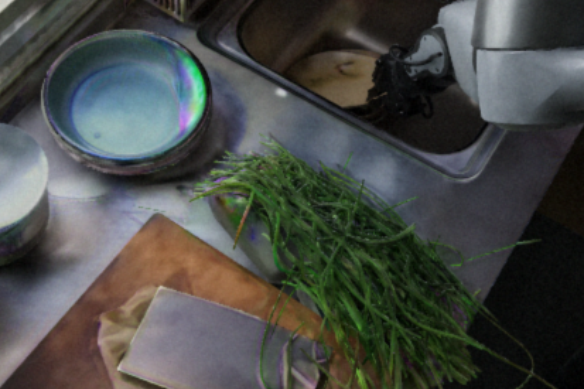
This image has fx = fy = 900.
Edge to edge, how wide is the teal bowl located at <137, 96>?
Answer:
19.6 centimetres
